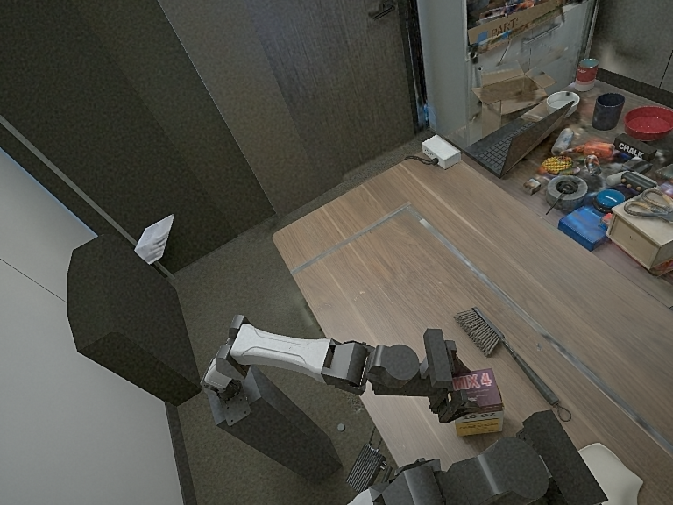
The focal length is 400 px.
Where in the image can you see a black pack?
(640,148)

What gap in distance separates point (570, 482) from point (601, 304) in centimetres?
74.5

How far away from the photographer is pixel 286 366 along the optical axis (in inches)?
28.86

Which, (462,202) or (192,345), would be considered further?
(192,345)

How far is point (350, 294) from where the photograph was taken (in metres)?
1.223

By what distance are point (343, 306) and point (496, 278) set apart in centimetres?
44.1

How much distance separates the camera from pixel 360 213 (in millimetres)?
1428

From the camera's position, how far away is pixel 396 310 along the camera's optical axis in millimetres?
1144

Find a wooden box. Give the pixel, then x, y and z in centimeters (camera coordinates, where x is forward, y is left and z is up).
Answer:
[643,234], at (100.5, -76.9, 4.5)

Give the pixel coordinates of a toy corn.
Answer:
(563, 167)

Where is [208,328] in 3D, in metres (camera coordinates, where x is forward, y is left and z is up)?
(2.423, 0.775, -0.458)

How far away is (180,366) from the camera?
205.4 centimetres

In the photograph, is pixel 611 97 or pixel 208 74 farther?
pixel 208 74

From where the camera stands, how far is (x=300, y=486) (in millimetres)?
1738

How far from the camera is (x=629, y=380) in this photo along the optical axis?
0.878 metres

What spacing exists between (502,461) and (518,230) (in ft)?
3.074

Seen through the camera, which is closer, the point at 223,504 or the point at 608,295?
the point at 608,295

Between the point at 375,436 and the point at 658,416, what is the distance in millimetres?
1176

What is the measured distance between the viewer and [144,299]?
2100mm

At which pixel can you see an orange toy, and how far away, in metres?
(588, 148), 1.377 metres

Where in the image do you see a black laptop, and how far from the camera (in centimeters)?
(493, 159), 149.3 centimeters

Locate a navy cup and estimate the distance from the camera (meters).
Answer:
[605, 118], 1.423 meters

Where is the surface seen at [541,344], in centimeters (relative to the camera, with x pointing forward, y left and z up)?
(97.5, -50.0, -22.5)
